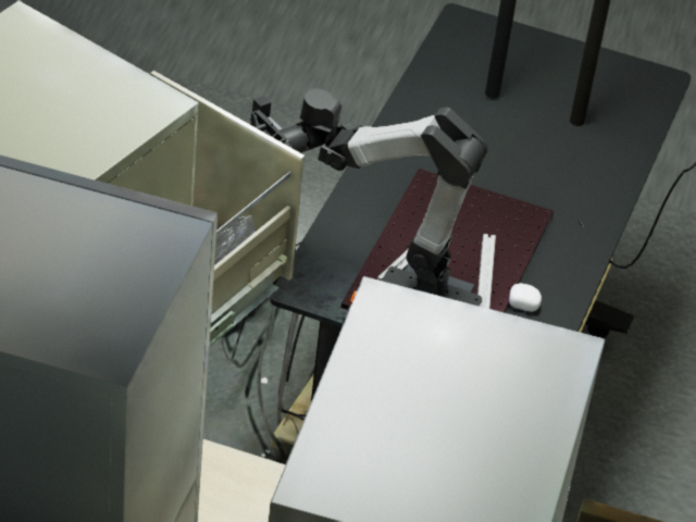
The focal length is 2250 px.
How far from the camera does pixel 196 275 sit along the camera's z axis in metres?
2.678

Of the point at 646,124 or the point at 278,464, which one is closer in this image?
the point at 278,464

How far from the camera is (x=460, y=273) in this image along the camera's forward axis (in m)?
4.584

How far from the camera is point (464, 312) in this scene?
3.383 meters

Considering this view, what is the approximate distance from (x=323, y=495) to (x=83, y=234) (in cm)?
63.4

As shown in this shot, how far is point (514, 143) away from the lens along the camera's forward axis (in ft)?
16.132

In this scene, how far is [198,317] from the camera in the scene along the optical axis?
9.027 ft

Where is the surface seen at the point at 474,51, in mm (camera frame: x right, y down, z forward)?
(289, -478, 5142)

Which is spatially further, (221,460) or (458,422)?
(221,460)

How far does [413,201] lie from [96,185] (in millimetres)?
2061

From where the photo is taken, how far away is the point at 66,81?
354.9cm

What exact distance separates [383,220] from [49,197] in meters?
2.048

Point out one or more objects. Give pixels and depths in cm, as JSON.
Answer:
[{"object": "cabinet", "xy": [209, 214], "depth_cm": 269.9}]

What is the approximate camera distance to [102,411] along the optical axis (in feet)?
8.284

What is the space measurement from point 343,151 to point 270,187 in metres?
0.359

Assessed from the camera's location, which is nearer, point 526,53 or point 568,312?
point 568,312

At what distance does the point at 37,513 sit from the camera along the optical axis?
2.683 metres

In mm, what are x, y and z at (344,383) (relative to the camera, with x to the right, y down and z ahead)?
(-5, 177, 3257)
